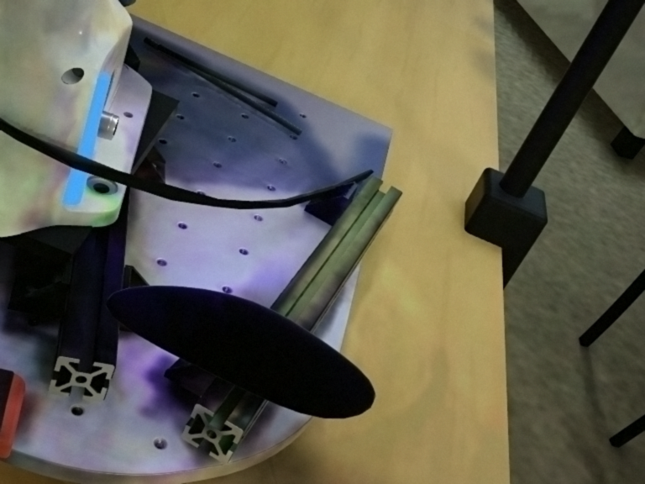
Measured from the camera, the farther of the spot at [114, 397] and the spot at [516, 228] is the spot at [516, 228].
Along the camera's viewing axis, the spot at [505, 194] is 0.656 metres out.
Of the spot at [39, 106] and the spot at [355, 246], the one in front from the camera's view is the spot at [39, 106].
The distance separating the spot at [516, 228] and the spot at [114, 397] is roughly 0.365 metres.
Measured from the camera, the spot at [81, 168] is 0.388 metres away.
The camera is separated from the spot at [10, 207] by 0.408 metres.
